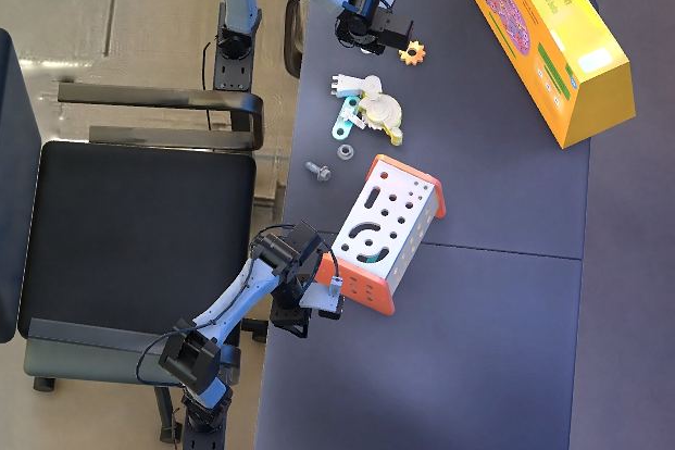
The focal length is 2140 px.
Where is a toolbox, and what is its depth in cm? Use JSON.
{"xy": [384, 279], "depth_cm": 408.9}
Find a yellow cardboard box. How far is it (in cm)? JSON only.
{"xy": [561, 78], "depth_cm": 416.9}
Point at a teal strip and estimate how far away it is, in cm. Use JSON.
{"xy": [347, 125], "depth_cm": 437.5}
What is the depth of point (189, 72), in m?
5.209
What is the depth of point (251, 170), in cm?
451.3
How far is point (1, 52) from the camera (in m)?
4.085
